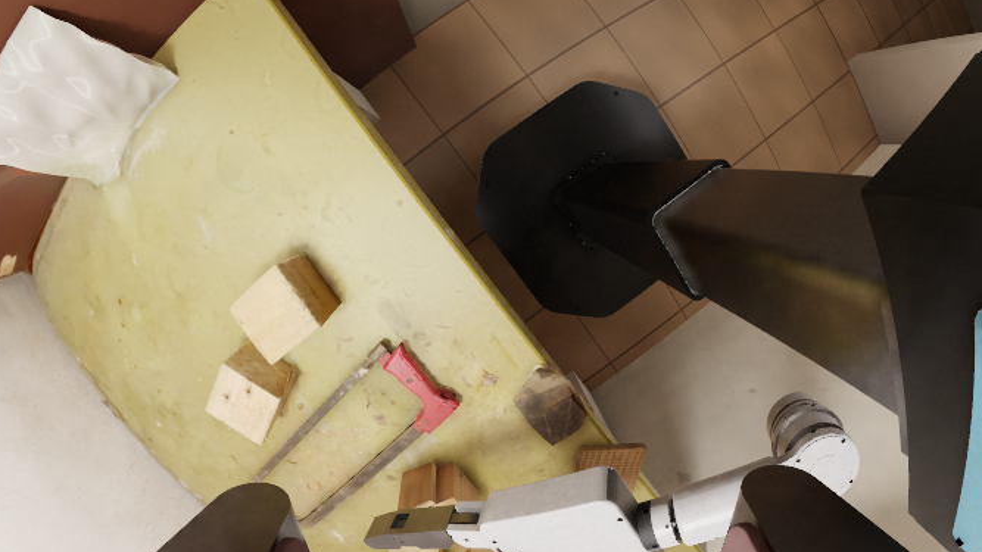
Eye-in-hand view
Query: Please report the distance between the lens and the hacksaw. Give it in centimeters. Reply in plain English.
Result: The distance between the lens and the hacksaw is 50.0 cm.
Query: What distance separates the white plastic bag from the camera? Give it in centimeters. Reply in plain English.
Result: The white plastic bag is at a depth of 25.1 cm.
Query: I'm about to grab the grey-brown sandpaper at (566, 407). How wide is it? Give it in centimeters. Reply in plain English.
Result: Measured across, the grey-brown sandpaper at (566, 407) comes to 7.4 cm.
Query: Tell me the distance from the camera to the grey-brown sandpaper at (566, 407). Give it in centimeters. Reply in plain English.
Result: In camera coordinates, the grey-brown sandpaper at (566, 407) has a depth of 53.9 cm.
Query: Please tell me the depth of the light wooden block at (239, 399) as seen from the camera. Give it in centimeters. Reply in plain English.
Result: The camera's distance to the light wooden block at (239, 399) comes out to 42.0 cm.
